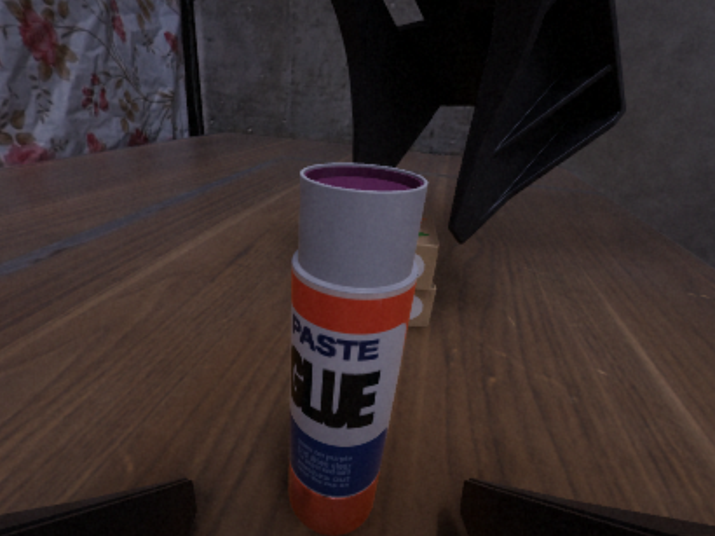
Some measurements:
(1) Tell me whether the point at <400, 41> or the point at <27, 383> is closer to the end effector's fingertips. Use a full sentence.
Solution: Of the point at <400, 41> and the point at <27, 383>, the fingers are closer to the point at <27, 383>.
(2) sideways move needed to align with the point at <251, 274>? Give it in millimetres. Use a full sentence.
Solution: The side offset from the fingertips to the point at <251, 274> works out to 50mm to the left.
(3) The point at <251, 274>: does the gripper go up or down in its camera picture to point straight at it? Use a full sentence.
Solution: To point straight at the point at <251, 274>, the robot's hand shifts in its camera picture up.
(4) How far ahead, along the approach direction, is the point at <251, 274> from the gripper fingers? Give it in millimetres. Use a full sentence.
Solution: Along the tool axis, the point at <251, 274> sits beyond the tool tip by 149mm.
